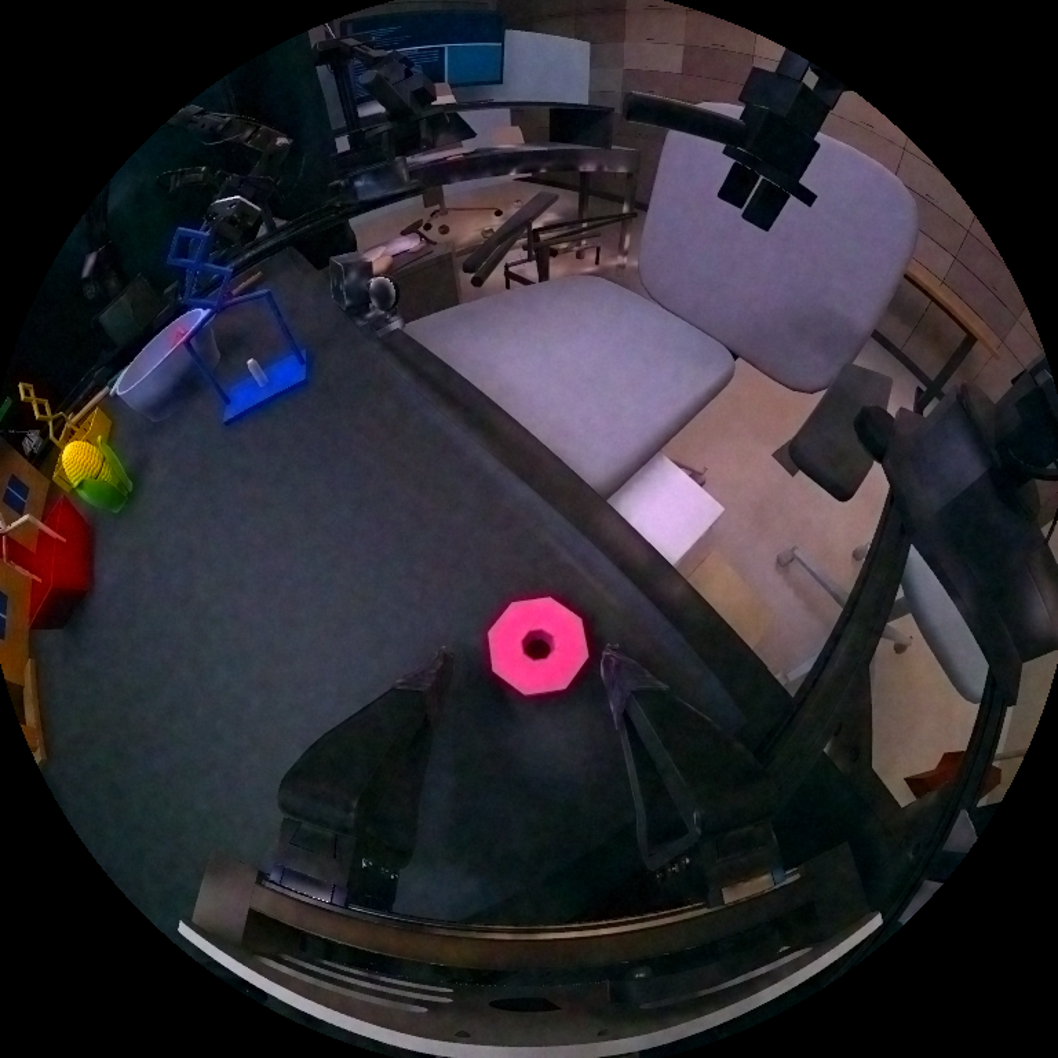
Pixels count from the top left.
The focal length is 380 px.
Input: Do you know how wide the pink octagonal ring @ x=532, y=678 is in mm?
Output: Probably around 34 mm.
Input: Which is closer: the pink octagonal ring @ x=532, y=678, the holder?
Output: The pink octagonal ring is closest.
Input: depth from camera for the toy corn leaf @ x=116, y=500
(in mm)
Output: Looks like 174 mm.
